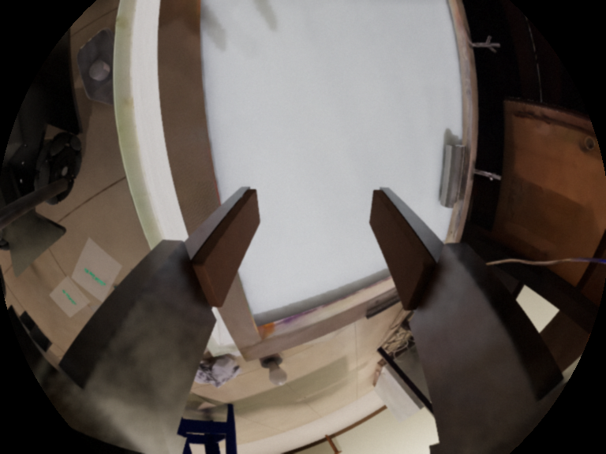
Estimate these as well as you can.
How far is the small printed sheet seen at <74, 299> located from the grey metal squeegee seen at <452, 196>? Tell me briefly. Best guess: 98 centimeters.
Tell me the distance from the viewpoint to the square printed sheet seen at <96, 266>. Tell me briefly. Estimated at 35 centimeters.
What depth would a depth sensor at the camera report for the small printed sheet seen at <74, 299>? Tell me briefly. It's about 33 centimeters away.
